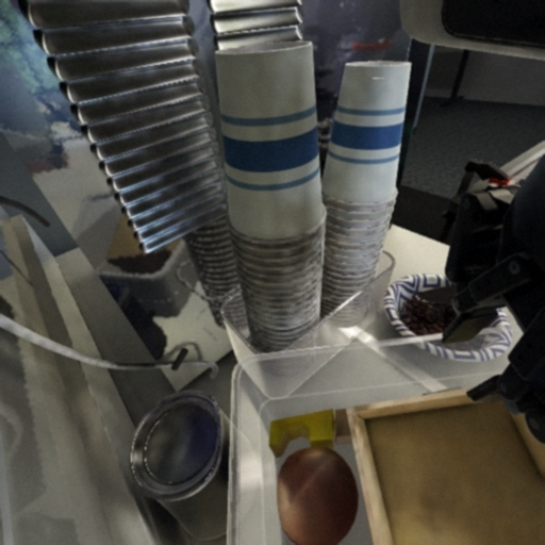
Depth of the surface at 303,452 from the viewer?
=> Somewhere near 28.2 cm.
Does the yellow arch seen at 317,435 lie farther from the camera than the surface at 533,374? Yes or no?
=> Yes
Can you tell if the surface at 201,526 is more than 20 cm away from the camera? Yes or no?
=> Yes
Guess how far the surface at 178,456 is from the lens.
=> Its depth is about 21.5 cm.
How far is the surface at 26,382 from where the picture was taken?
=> About 20.2 cm from the camera.
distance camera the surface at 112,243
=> Somewhere near 22.6 cm.
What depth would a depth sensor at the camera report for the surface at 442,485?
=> It's about 23.9 cm away.
